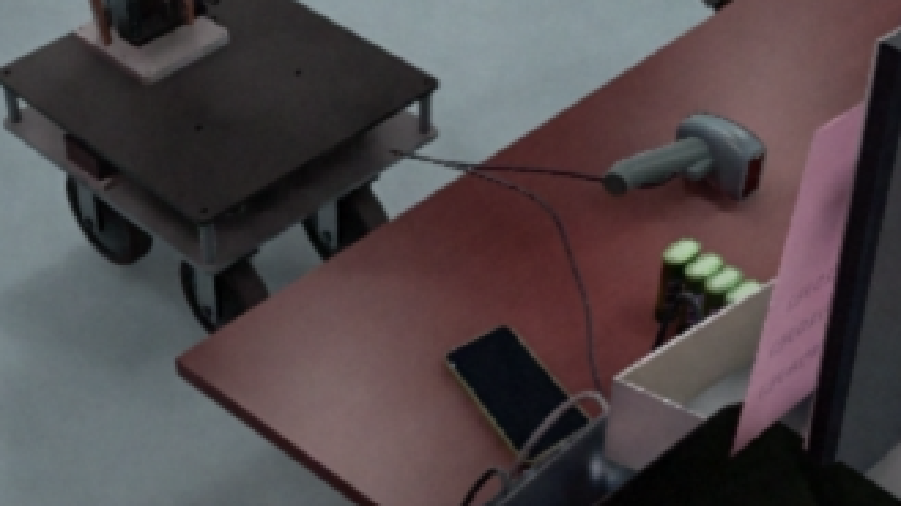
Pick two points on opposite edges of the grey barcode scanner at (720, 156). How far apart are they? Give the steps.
Physical span ≈ 12.4 cm
Edges: (638, 153), (766, 159)
Span in pixels = √((766 − 638)² + (159 − 153)²) = 128 px
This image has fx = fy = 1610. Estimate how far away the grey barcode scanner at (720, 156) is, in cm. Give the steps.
Depth = focal length × physical span ÷ span in pixels = 1610 × 12.4 ÷ 128 = 156.0 cm
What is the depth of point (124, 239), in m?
2.649
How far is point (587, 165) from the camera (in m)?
1.678
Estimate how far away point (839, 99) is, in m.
1.734
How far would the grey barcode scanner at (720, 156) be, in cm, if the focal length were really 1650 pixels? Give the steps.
Depth = focal length × physical span ÷ span in pixels = 1650 × 12.4 ÷ 128 = 159.8 cm
